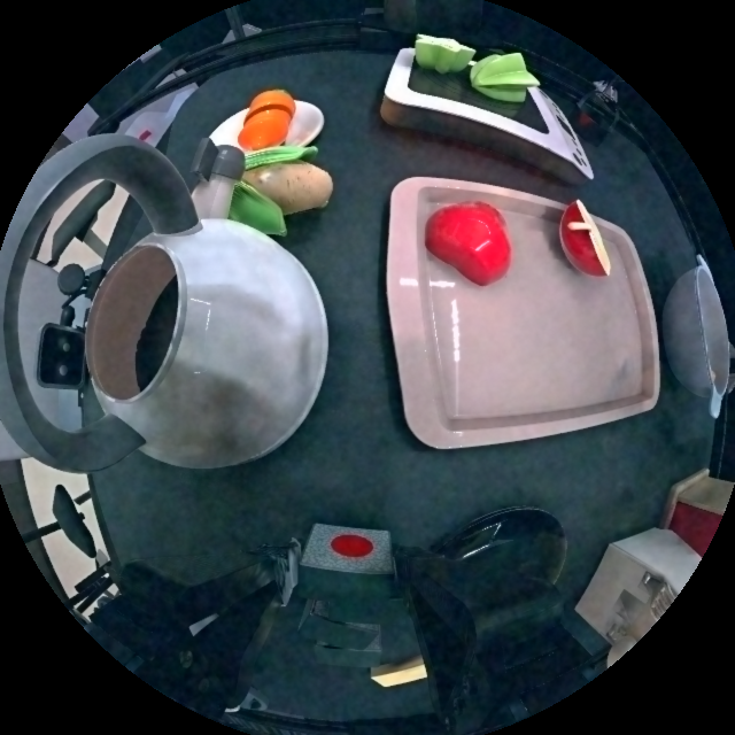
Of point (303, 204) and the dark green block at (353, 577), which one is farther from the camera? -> Point (303, 204)
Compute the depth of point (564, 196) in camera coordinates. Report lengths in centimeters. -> 14.2cm
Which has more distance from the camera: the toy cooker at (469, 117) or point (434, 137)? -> Point (434, 137)
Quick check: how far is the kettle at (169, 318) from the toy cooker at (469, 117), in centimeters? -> 22.9cm
